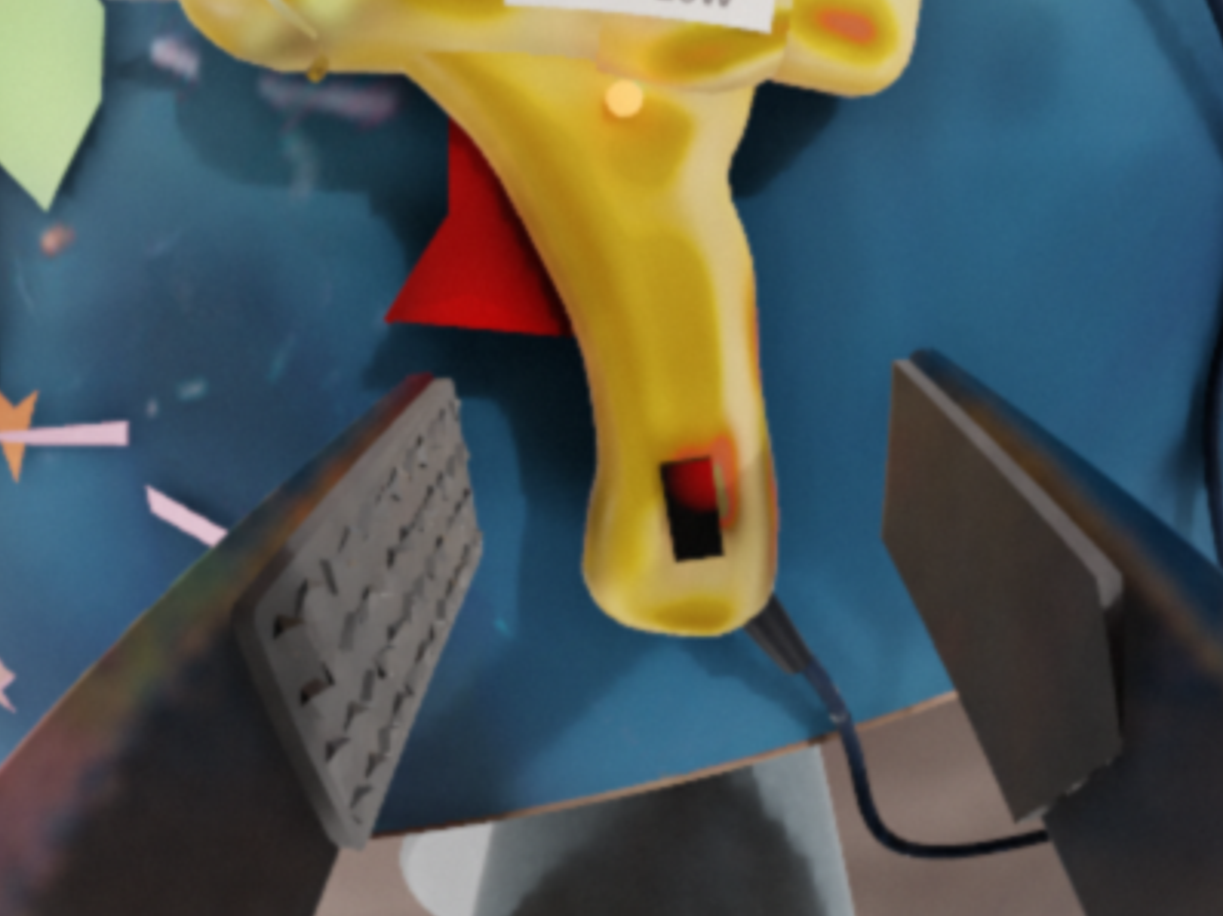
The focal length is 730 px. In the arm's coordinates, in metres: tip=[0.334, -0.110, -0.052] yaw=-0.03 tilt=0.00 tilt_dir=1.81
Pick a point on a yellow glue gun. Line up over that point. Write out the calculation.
Yellow glue gun: pixel (619, 44)
Where the gripper would land: (676, 437)
Gap right in the picture ≈ -0.005 m
Gap up in the picture ≈ 0.051 m
Picture right, in the arm's axes = (cos(yaw), sin(yaw)) = (cos(-0.03), sin(-0.03)) = (1.000, -0.030)
Picture up, in the arm's axes = (-sin(yaw), cos(yaw)) = (0.030, 1.000)
Move = gap right * picture right + gap up * picture up = -0.005 * (1.000, -0.030) + 0.051 * (0.030, 1.000) = (-0.003, 0.051) m
Target = tip + move = (0.334, -0.110) + (-0.003, 0.051) = (0.331, -0.059) m
Length of the move = sqrt((-0.003)^2 + 0.051^2) = 0.051 m
Lined up to begin with (within 0.02 m)? 0.051 >= 0.02, so no
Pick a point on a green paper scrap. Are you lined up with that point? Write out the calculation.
Green paper scrap: pixel (29, 7)
Where the gripper would land: (676, 437)
Gap right in the picture ≈ -0.121 m
Gap up in the picture ≈ 0.088 m
Picture right, in the arm's axes = (cos(yaw), sin(yaw)) = (cos(-0.03), sin(-0.03)) = (1.000, -0.030)
Picture up, in the arm's axes = (-sin(yaw), cos(yaw)) = (0.030, 1.000)
Move = gap right * picture right + gap up * picture up = -0.121 * (1.000, -0.030) + 0.088 * (0.030, 1.000) = (-0.118, 0.092) m
Target = tip + move = (0.334, -0.110) + (-0.118, 0.092) = (0.216, -0.018) m
Length of the move = sqrt((-0.118)^2 + 0.092^2) = 0.150 m
Lined up (within 0.02 m)? 0.150 >= 0.02, so no
